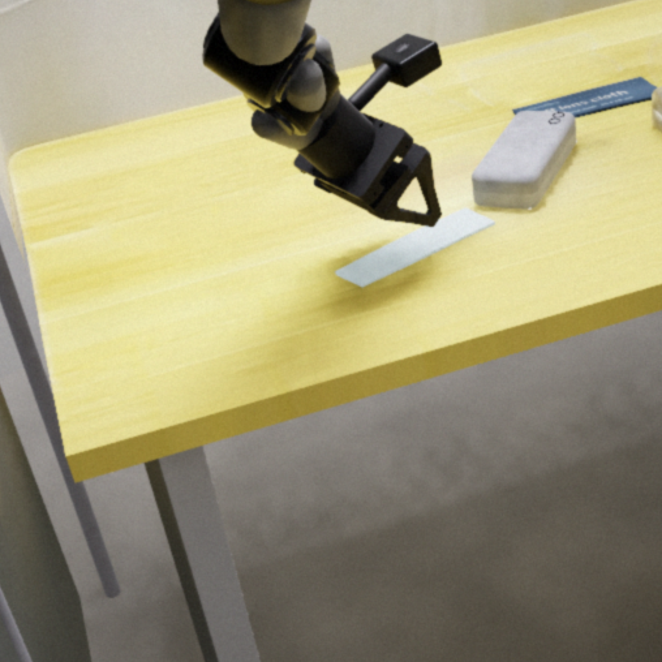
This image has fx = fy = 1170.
Which is the closer of the two, the spot at pixel x=63, y=494 or the spot at pixel x=648, y=602? Format: JSON
Answer:
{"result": "spot at pixel x=648, y=602"}
The spot at pixel x=355, y=490: more than 4 m from the lens or not? Format: JSON
Answer:
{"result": false}
Find how much deeper the spot at pixel x=17, y=365 is than the spot at pixel x=516, y=516 in this image. Measure in m. Roughly is fine. Format: JSON
Answer:
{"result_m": 0.6}
Estimate depth: the spot at pixel x=468, y=518. Measure in m. Roughly is fine. Format: JSON
Answer:
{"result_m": 1.8}
So how far away from us is the spot at pixel x=546, y=402 in this picture, in m? Roughly is fine. Format: JSON
Answer:
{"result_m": 2.1}
For the log: distance between the spot at pixel x=546, y=402 and the spot at pixel x=63, y=494, in m? Roughly is fine. Format: JSON
Answer:
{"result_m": 0.9}
